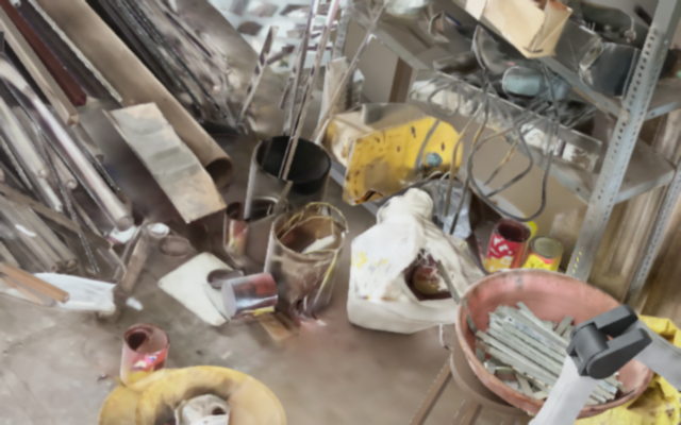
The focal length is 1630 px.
Query: How far is the grey slotted rack at (628, 174) located from the spot at (634, 377), in centimeters?
Result: 80 cm
Query: What is the distance between the camera and the open cylindrical container at (306, 276), in centimeters?
Result: 450 cm
Query: What's the z-distance of the grey slotted rack at (628, 174) from the camera, in centimeters?
Result: 422 cm
Query: Judging from the image, how far is the flat white panel at (188, 282) from the shiny can at (246, 298), in centimeters?
Result: 23 cm
Query: Along the viewing direction, how far away is the shiny can at (246, 298), in centimeters?
Result: 446 cm
Query: Roughly how far is the open cylindrical container at (306, 276) from the spot at (657, 405) in the actual scene, in centimeters?
Result: 101 cm
Query: Compute the depth of the open red can at (135, 375) in camera coordinates. Measure in centimeters.
Result: 422 cm
Query: is the flat white panel at (188, 282) nearer to camera compared to the spot at (634, 377)
Result: No
